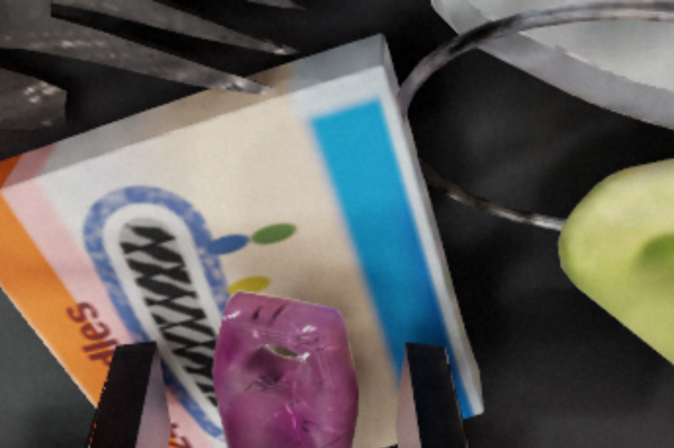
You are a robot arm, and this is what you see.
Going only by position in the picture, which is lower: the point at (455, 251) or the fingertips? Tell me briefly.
The fingertips are lower in the picture.
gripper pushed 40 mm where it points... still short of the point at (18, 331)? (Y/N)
N.
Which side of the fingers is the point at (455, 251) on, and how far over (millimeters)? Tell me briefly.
29 mm right or so.
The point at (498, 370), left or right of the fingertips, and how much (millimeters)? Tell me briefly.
Estimate: 41 mm right.
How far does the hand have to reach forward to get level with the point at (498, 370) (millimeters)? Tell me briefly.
15 mm along the approach axis.
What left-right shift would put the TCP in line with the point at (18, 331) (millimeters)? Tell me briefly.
Roughly 49 mm left for the point at (18, 331).
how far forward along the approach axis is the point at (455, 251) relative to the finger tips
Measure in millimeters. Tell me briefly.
About 15 mm, forward only.
